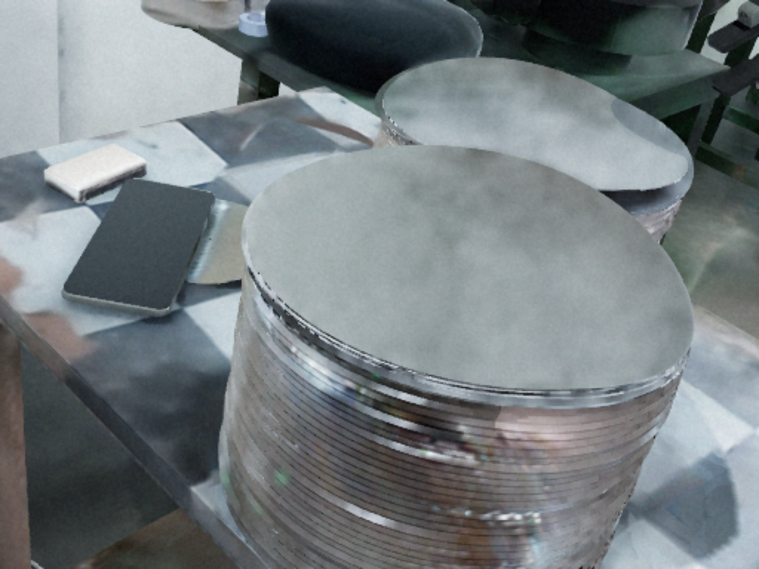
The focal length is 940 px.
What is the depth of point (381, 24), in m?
1.11
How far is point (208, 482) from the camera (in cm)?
53.0
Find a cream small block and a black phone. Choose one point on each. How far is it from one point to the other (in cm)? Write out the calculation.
Cream small block: at (82, 187), depth ≈ 73.4 cm
Black phone: at (123, 252), depth ≈ 67.4 cm
Difference across the image ≈ 7.2 cm
Depth difference = 73.4 − 67.4 = 6.0 cm
Straight-line distance = √(difference across the image² + depth difference²) = √(7.2² + 6.0²) = 9.4 cm
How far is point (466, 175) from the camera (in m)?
0.56
